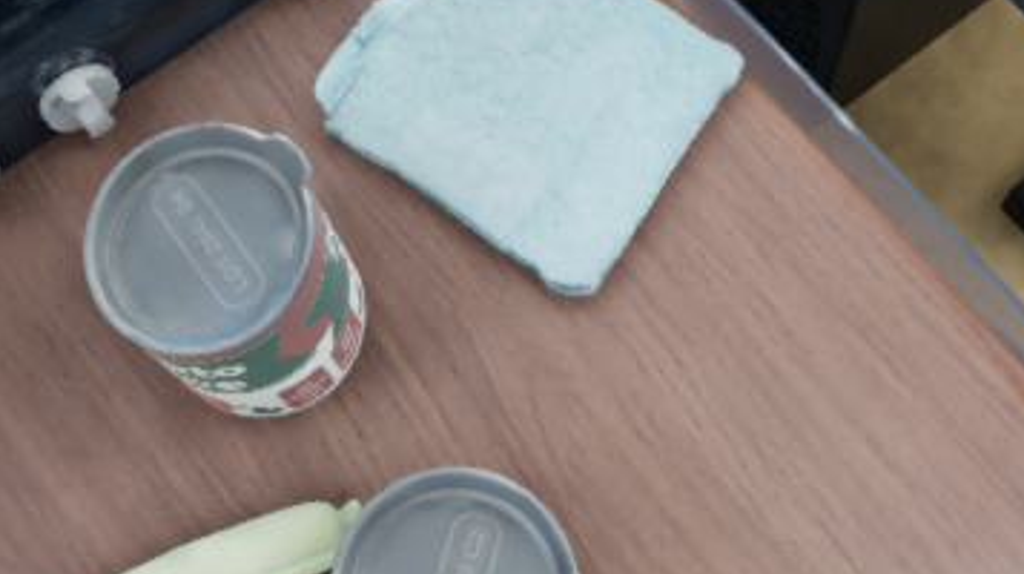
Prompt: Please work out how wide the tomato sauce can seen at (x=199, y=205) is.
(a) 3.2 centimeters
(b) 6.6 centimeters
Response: (b)

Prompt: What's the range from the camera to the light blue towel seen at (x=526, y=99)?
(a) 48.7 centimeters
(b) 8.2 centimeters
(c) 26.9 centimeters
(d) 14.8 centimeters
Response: (a)

